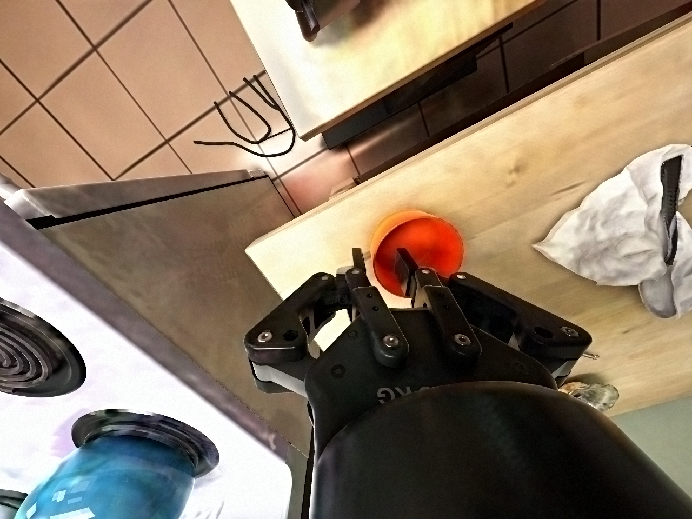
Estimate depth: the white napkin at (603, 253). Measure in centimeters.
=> approx. 22.3 cm
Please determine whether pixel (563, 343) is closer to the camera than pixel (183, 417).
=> yes
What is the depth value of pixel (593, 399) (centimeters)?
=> approx. 31.9 cm
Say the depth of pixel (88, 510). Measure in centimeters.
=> approx. 26.2 cm
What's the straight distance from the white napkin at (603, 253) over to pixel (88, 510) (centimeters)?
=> approx. 67.2 cm
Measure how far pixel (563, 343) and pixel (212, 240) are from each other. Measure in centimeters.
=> approx. 55.6 cm
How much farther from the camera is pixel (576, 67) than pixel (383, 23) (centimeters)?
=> approx. 57.9 cm
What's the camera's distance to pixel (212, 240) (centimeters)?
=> approx. 47.6 cm
